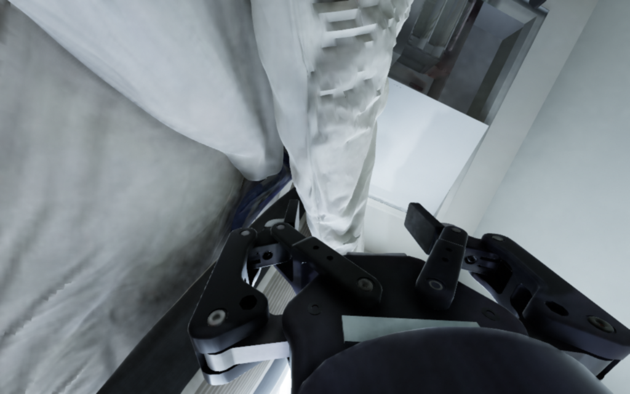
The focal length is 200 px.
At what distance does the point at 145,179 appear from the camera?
0.173 meters

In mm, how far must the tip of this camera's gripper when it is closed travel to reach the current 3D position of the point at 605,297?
1778

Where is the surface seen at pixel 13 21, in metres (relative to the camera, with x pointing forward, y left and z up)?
(0.106, 0.159, 0.092)

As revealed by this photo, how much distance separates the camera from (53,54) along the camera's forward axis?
0.116 m

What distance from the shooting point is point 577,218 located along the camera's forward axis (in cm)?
124.6

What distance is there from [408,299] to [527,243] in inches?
80.67

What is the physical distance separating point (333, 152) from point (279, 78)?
73 millimetres

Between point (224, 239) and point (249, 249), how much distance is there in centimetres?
37.1

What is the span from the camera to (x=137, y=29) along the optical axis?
8.7 cm

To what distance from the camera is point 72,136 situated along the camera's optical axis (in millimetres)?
133

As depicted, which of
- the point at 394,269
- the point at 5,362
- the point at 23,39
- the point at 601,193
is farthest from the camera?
the point at 601,193

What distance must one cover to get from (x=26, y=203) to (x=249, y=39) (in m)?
0.187

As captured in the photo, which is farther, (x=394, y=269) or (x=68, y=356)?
(x=68, y=356)

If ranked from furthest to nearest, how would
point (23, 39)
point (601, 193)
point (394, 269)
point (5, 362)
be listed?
point (601, 193) → point (5, 362) → point (23, 39) → point (394, 269)

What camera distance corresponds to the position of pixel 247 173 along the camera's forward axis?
0.307m

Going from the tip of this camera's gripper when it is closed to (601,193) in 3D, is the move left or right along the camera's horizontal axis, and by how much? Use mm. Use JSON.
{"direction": "right", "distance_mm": 1669}

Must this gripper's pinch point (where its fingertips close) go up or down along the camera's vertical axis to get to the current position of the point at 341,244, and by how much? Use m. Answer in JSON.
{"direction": "down", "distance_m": 0.061}

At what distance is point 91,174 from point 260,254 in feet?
0.478

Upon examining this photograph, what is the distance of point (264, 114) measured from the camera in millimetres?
223

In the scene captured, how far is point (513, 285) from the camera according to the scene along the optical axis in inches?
3.66

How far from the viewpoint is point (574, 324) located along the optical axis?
0.065 meters

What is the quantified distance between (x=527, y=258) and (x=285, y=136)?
0.172 meters

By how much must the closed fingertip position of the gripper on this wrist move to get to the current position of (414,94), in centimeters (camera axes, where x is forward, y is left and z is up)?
(141.4, -75.5, 81.7)

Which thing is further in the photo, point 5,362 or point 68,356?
point 68,356

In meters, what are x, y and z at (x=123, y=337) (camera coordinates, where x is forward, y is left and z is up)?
(0.228, 0.218, -0.160)

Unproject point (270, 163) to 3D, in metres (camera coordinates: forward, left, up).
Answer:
(0.298, 0.066, 0.050)

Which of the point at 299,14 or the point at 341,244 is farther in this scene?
the point at 341,244
